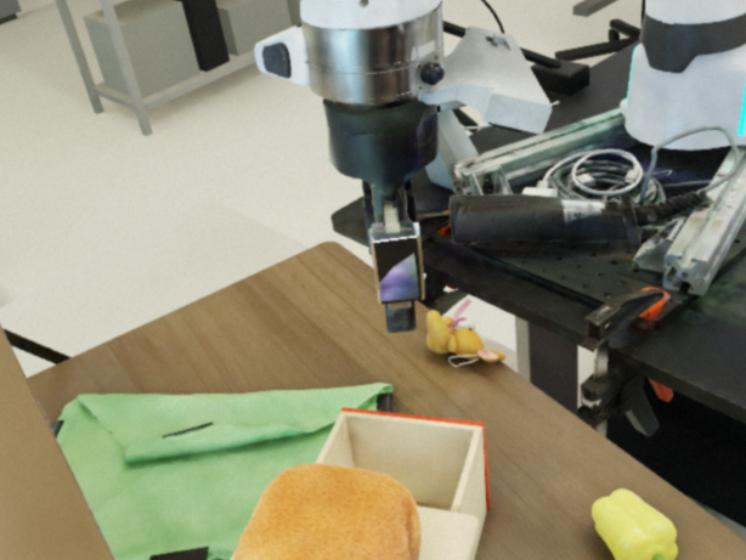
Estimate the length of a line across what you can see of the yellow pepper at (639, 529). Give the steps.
Real size ≈ 4.5 cm
Opposite edges: (609, 548), (663, 515)
Size in the image = √((663 - 609)² + (548 - 515)²) = 63 px
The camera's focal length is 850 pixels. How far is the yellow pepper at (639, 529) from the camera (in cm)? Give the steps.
Distance from the camera = focal length · real size / size in the image = 850 · 4.5 / 63 = 60.7 cm
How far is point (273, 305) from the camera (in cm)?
96.7
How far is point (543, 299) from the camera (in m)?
0.87
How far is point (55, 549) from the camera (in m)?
0.55
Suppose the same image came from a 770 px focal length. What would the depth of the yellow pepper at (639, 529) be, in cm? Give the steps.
Distance from the camera = focal length · real size / size in the image = 770 · 4.5 / 63 = 55.0 cm
